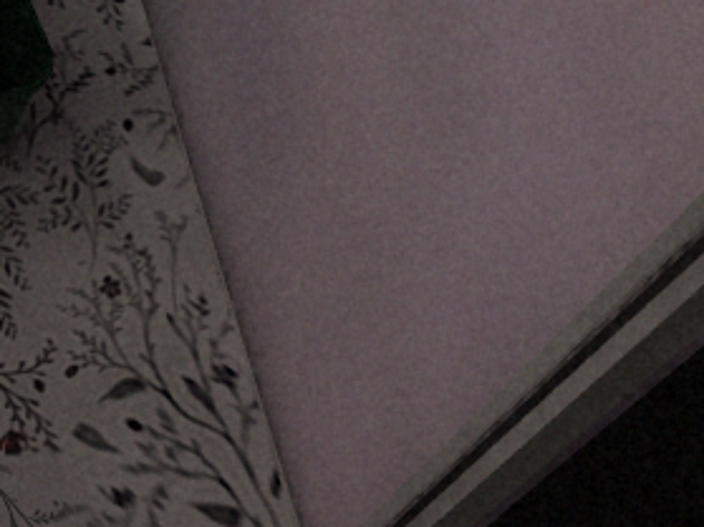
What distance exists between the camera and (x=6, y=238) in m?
1.188

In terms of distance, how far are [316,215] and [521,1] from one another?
267mm

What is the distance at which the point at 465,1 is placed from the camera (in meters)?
0.917

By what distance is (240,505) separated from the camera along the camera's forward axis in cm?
115.6

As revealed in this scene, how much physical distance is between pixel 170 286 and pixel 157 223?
47 mm

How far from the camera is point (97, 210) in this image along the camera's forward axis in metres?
1.219

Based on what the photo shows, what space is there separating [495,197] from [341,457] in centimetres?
25.8

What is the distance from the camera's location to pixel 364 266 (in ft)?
3.454

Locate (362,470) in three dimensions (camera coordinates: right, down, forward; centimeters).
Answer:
(0.6, 12.1, 109.0)

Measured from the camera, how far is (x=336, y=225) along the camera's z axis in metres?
1.079

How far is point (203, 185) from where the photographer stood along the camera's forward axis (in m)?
1.259

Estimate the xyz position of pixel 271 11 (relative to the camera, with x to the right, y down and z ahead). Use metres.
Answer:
(-0.049, -0.153, 1.123)

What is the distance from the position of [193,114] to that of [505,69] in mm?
410

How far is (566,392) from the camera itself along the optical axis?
0.822 m

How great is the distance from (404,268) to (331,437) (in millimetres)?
157

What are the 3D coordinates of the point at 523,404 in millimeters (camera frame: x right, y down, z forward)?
(79, 65, 871)

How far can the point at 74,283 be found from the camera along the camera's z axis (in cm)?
118.9
